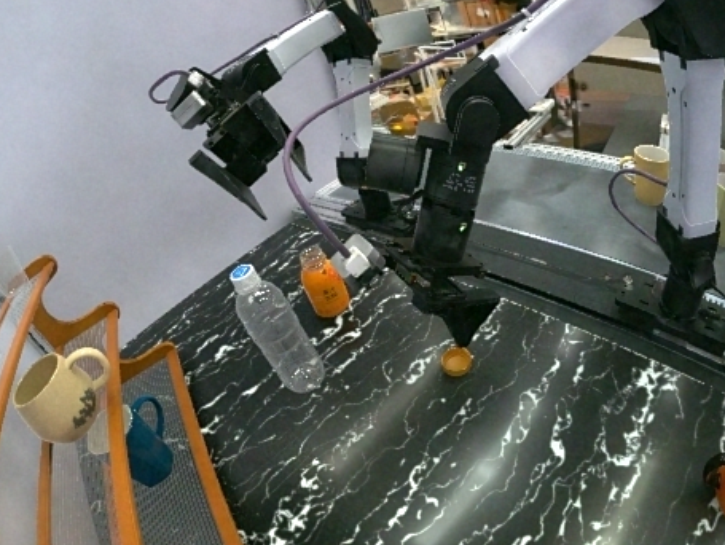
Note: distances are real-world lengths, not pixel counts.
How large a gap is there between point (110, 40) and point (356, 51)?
524 mm

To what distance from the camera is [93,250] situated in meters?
0.693

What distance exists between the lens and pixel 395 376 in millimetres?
512

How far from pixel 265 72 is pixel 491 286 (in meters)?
0.488

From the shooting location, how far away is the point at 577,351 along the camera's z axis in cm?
45.5

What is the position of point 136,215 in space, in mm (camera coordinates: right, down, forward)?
(-504, -132, 745)

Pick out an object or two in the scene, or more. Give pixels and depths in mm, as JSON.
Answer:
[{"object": "orange bottle", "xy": [325, 286], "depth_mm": 602}, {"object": "wooden shelf rack", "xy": [110, 525], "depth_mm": 242}, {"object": "blue mug", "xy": [141, 454], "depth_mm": 381}, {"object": "beige mug", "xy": [62, 402], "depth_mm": 302}, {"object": "clear bottle", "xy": [257, 316], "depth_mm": 428}]

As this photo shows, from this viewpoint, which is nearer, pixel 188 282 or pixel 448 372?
pixel 448 372

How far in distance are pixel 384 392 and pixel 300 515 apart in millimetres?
195

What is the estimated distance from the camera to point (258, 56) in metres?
0.494

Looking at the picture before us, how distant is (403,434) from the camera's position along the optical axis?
1.437 ft

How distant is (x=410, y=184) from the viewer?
0.348 m

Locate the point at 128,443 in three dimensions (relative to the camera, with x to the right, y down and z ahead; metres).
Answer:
(-0.276, 0.209, 0.365)

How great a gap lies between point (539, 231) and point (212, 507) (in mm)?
689

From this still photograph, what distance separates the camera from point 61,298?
26.02 inches

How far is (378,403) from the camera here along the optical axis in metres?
0.483

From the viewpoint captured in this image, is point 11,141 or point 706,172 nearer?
point 706,172

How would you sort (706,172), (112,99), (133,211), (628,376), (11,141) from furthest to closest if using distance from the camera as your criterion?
(133,211)
(112,99)
(11,141)
(628,376)
(706,172)
